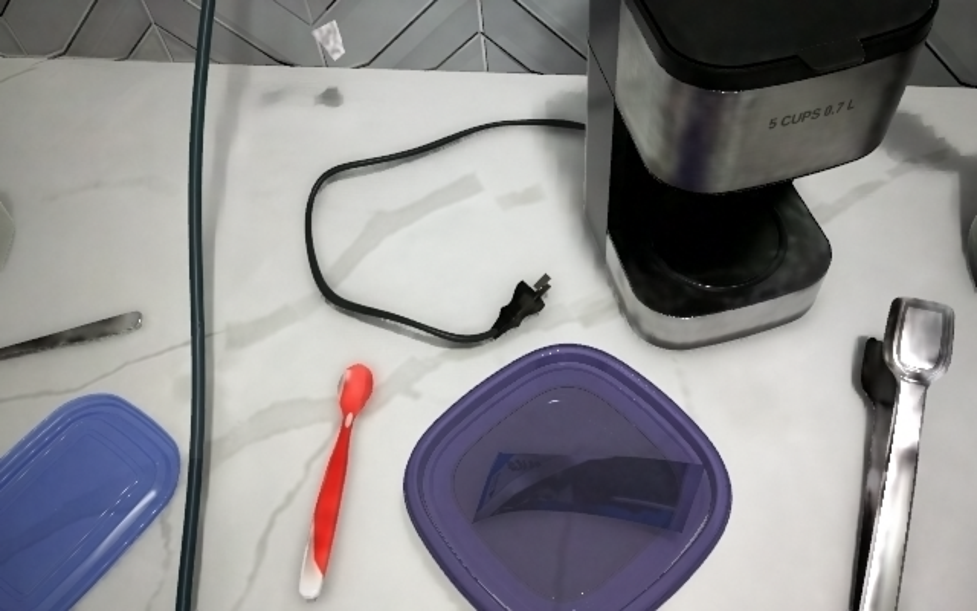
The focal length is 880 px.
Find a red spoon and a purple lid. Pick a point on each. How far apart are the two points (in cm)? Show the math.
Red spoon: pixel (322, 536), depth ≈ 55.6 cm
Purple lid: pixel (496, 506), depth ≈ 52.0 cm
Difference in the image plane ≈ 11.3 cm
Depth difference = 55.6 - 52.0 = 3.6 cm
Total distance = √(difference in the image plane² + depth difference²) = √(11.3² + 3.6²) = 11.9 cm
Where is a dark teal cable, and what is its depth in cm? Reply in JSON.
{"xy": [196, 381], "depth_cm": 55.6}
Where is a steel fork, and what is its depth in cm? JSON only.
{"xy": [116, 323], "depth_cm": 66.4}
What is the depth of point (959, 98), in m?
0.730
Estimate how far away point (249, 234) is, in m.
0.709
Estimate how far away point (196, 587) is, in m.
0.554
